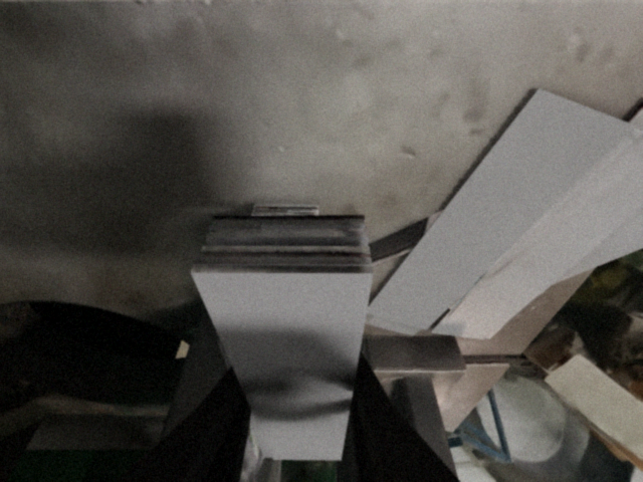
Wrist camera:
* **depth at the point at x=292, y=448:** 6 in.
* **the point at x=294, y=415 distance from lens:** 5 in.
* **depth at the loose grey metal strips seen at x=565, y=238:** 8 in.
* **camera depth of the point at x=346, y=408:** 4 in.
